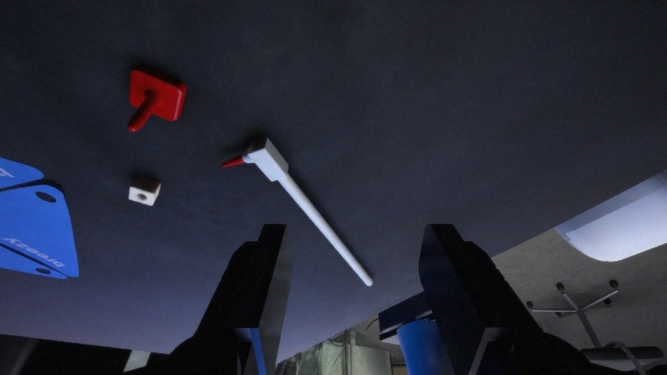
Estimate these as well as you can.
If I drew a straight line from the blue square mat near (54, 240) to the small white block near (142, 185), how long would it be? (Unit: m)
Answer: about 0.162 metres
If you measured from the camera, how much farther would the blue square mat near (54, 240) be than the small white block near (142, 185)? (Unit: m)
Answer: about 0.074 metres
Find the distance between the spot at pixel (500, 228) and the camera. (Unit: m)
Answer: about 0.268 metres
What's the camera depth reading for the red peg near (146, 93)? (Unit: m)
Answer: about 0.159 metres
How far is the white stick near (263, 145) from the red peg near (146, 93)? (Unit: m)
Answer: about 0.067 metres
